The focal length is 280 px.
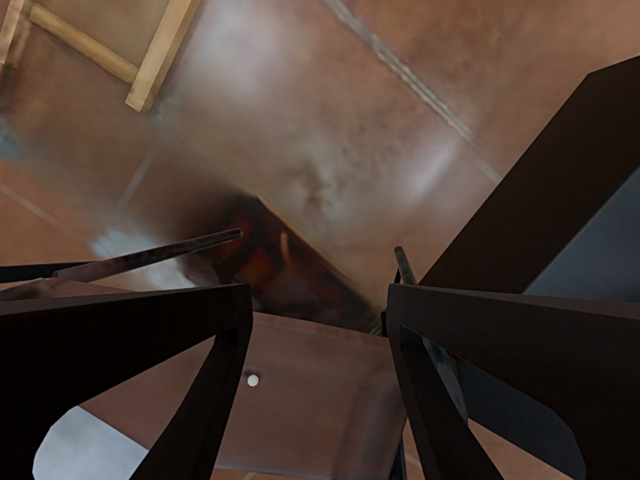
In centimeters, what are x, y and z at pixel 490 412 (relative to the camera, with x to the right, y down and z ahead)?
(23.8, 24.0, 38.3)

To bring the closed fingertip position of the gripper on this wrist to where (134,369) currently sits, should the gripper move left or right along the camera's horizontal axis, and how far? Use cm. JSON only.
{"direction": "left", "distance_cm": 2.3}

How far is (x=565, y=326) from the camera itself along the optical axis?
2.5cm

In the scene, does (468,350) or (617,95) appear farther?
(617,95)

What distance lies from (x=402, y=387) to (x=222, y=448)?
279mm

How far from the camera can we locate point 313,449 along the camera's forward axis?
0.862 feet

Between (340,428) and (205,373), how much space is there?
9.60 inches

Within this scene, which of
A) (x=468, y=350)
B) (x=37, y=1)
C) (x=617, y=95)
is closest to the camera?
(x=468, y=350)

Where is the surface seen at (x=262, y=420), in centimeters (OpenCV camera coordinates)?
(-5.3, 16.6, 25.6)

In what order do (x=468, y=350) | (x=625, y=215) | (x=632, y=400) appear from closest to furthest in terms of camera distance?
(x=632, y=400), (x=468, y=350), (x=625, y=215)

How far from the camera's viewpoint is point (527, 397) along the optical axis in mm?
376

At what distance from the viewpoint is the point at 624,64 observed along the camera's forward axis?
1.305 feet

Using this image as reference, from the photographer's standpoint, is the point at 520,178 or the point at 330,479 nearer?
the point at 330,479

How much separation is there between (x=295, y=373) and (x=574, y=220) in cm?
36.5

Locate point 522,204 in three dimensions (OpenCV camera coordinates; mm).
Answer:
(312, -54, 422)

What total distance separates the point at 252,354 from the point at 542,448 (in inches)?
18.13

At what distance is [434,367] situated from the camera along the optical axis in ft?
0.212

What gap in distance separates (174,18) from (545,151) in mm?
639

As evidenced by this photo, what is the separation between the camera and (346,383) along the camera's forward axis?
0.244m

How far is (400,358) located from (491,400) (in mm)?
421

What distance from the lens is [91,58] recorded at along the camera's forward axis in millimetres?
476

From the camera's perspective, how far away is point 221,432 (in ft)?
0.201

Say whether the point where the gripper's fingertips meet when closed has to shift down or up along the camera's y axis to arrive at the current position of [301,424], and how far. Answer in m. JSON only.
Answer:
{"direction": "down", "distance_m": 0.151}

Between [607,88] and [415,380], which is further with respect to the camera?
[607,88]

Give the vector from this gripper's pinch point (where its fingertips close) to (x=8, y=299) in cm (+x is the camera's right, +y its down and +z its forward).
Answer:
(-22.7, 2.4, 12.1)

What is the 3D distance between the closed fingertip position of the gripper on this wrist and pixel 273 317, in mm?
169

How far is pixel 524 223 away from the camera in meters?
0.396
